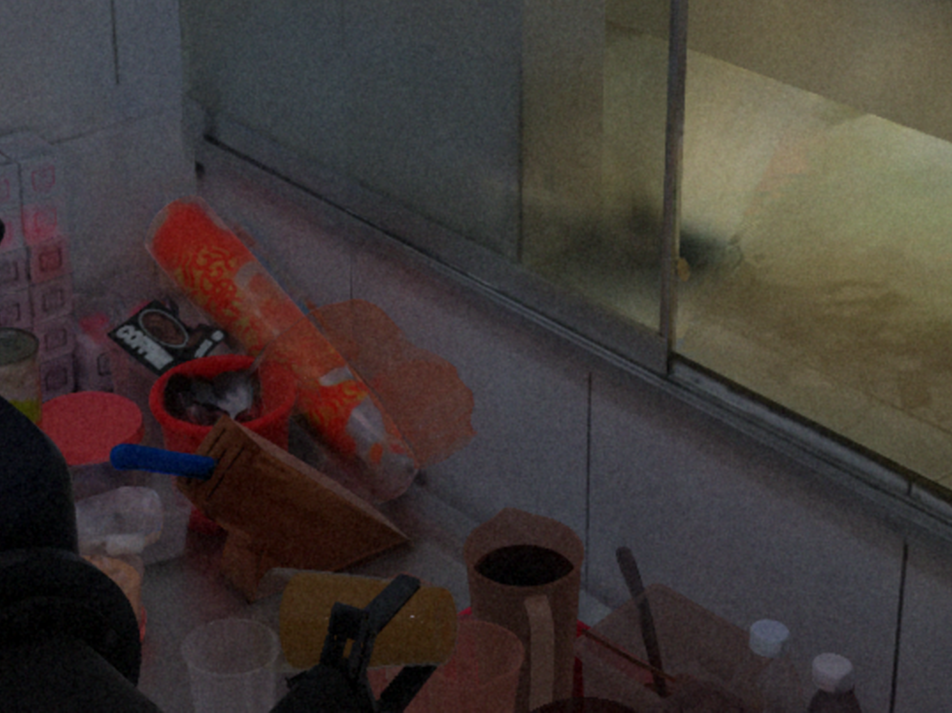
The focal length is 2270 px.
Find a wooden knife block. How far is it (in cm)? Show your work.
Location: (282, 506)
Endpoints: (235, 591), (322, 474)
Size in the image = sqrt((322 - 235)^2 + (591 - 474)^2) = 146 px
True size ≈ 15.4 cm
Depth = focal length * true size / size in the image = 2270 * 15.4 / 146 = 239.4 cm
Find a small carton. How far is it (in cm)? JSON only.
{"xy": [2, 278], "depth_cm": 258.9}
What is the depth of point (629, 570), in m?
2.113
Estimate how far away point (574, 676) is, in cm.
225.0
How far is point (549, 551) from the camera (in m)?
2.194
